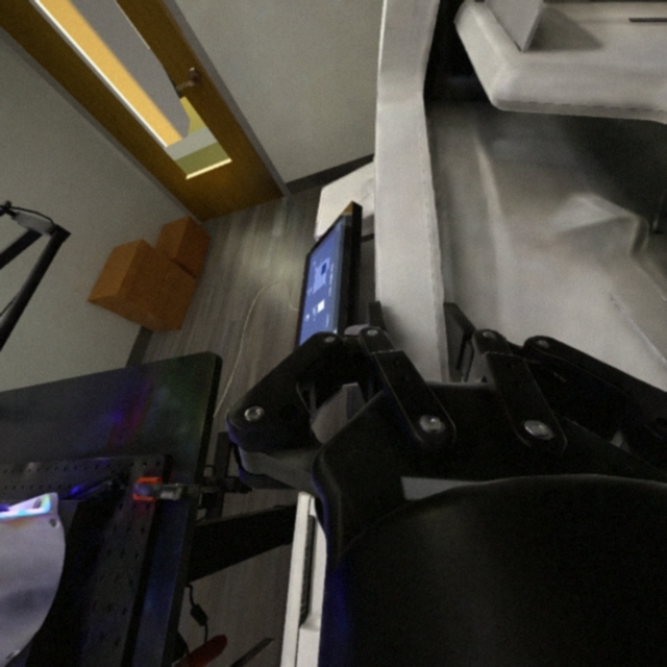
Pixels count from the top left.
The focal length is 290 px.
Question: Distance of the spot at (615, 264) from the lens?
Answer: about 7.8 inches

Question: what is distance of the spot at (497, 124) to the camera
Answer: about 10.8 inches

Question: The spot at (601, 399) closer than 2.4 inches to the lens? Reply YES or NO.
Answer: NO

Question: Work out how far the spot at (335, 440) is from the camera's viewpoint.
Answer: about 3.0 inches

